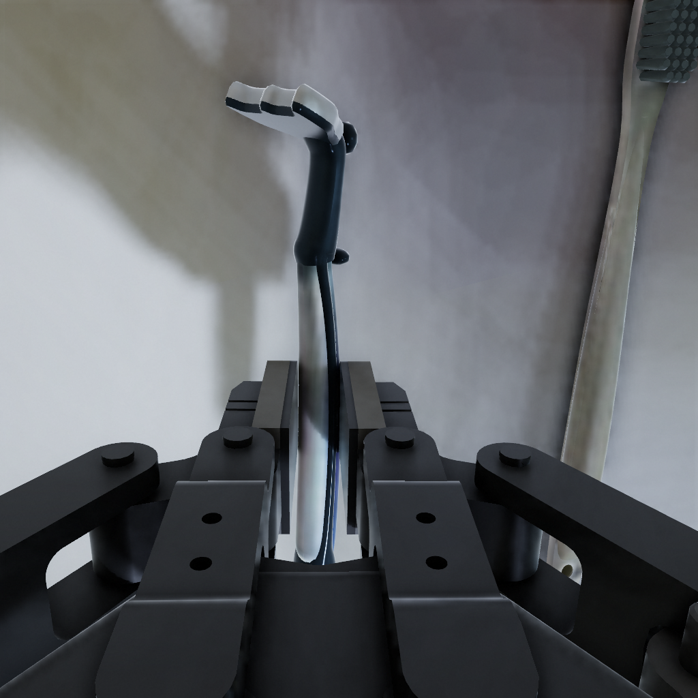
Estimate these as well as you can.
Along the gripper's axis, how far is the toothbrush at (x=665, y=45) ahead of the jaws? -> It's 2.6 centimeters.
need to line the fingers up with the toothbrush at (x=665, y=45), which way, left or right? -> Right, that's it.
